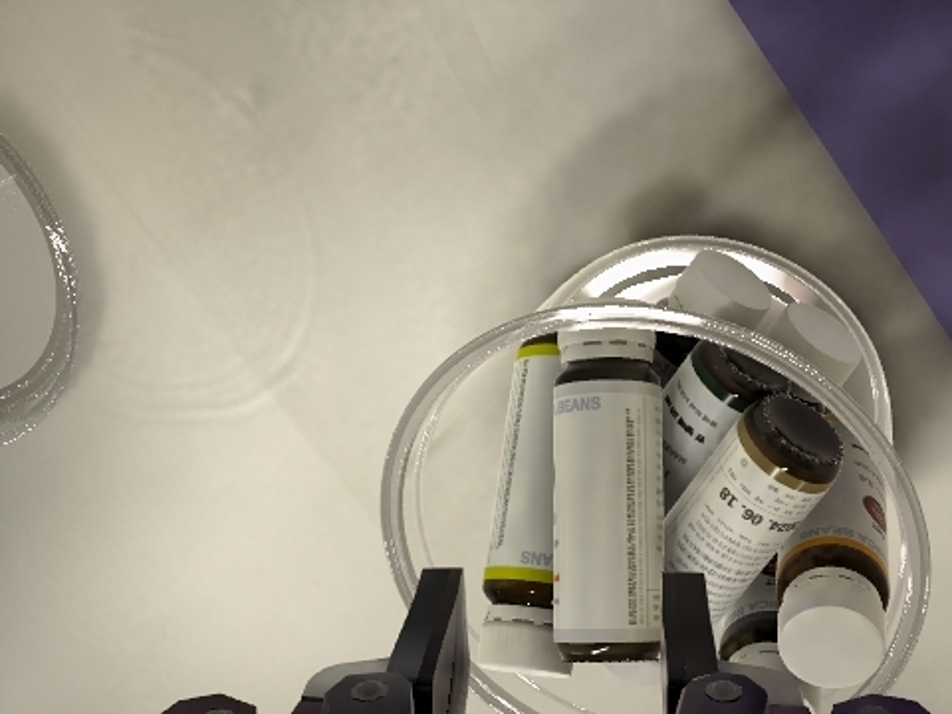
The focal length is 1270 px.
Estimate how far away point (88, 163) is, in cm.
34.2
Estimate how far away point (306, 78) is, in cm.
31.6
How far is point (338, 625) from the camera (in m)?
0.394
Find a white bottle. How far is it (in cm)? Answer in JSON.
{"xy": [613, 607], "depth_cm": 26.4}
